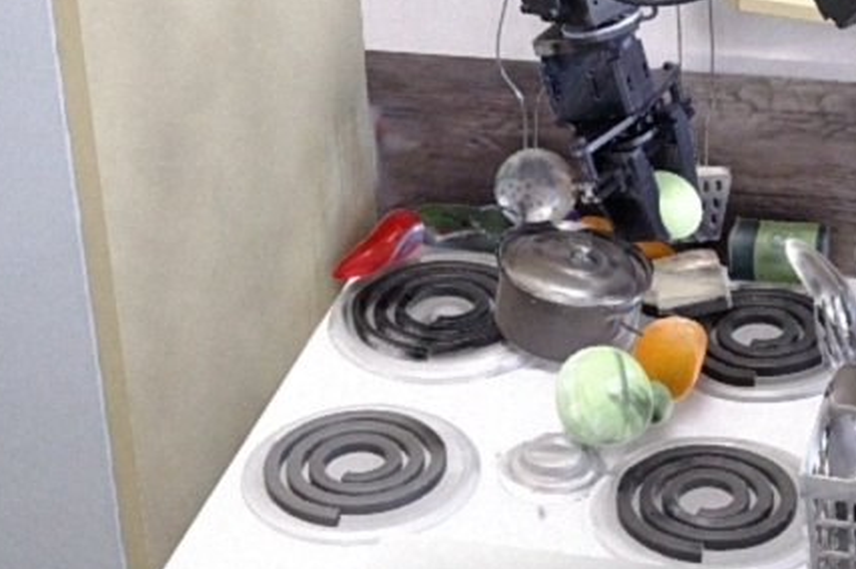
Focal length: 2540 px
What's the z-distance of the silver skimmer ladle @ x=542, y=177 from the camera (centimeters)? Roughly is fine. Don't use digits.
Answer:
One hundred fifty-four centimetres.
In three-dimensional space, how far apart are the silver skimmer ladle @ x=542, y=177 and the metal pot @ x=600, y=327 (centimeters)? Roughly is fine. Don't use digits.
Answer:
Thirteen centimetres.
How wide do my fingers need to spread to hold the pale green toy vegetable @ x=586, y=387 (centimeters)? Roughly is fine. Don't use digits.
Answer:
Five centimetres.
